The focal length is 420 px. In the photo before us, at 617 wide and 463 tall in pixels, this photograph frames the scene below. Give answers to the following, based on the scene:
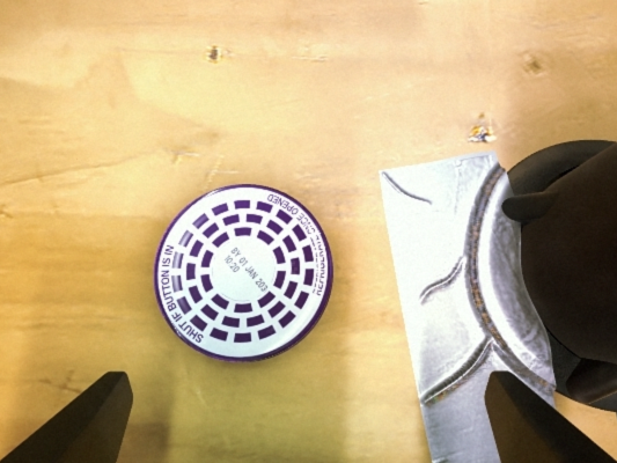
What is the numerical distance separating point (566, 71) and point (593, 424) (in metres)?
0.142

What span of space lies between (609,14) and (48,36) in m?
0.249

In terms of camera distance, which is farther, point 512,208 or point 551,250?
point 512,208

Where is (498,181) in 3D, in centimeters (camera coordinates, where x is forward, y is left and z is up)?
(16.4, -7.5, 2.0)

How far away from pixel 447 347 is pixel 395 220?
2.03 inches

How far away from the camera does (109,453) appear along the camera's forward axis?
0.091m

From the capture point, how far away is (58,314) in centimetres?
15.8

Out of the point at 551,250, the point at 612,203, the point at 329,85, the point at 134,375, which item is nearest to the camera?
the point at 612,203

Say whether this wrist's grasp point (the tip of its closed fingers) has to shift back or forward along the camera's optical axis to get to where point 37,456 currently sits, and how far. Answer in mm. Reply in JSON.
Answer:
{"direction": "back", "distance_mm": 27}

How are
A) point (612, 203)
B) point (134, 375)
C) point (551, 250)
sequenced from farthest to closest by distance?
1. point (134, 375)
2. point (551, 250)
3. point (612, 203)

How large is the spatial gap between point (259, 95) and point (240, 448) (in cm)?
13.8

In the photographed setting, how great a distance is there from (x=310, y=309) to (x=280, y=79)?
3.90 inches

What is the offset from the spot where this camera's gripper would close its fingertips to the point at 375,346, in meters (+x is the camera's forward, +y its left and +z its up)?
(0.053, -0.025, -0.005)

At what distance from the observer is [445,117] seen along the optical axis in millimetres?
175

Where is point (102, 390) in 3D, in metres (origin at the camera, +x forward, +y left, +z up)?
(0.091, 0.045, -0.035)

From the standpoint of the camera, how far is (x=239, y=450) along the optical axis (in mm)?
147

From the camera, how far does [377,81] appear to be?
0.179 metres

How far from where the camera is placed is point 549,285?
135mm

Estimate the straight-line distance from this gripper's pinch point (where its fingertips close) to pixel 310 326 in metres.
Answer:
0.046

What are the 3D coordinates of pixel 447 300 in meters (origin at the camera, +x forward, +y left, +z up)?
(0.158, -0.053, -0.026)

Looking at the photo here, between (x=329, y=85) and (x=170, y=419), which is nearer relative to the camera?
(x=170, y=419)

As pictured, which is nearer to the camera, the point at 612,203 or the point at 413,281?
the point at 612,203

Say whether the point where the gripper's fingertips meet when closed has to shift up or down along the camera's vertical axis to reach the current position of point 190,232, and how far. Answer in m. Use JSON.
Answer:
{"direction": "up", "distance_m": 0.037}

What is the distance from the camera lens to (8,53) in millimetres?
182

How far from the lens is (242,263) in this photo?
6.14 inches

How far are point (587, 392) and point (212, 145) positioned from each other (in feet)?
0.544

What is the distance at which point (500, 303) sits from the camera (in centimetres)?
15.2
